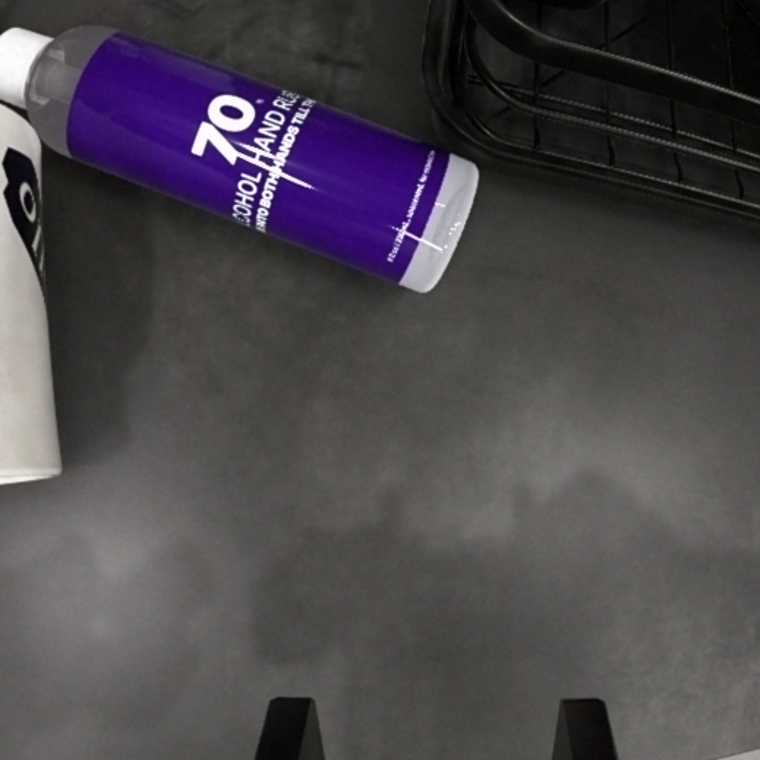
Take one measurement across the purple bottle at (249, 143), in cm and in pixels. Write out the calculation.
Actual span ≈ 4.5 cm
Edges: (221, 216), (272, 84)
Span in the image = √((272 − 221)² + (216 − 84)²) = 142 px
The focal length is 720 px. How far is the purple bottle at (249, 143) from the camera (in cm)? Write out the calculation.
Distance from the camera = focal length × actual span ÷ span in the image = 720 × 4.5 ÷ 142 = 22.8 cm
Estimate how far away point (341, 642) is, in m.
0.227
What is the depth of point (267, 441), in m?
0.236
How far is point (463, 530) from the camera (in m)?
0.246
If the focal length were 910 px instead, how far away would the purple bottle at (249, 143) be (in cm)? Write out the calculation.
Distance from the camera = focal length × actual span ÷ span in the image = 910 × 4.5 ÷ 142 = 28.8 cm
